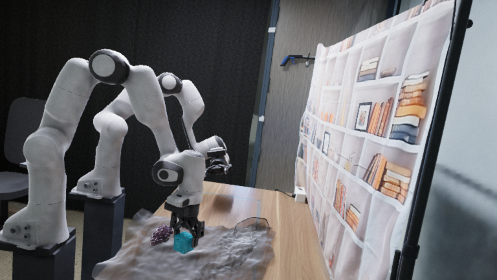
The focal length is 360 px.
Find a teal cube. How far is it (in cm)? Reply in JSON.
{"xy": [182, 245], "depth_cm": 126.5}
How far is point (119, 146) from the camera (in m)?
1.67
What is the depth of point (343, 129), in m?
1.36
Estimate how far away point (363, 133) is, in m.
1.15
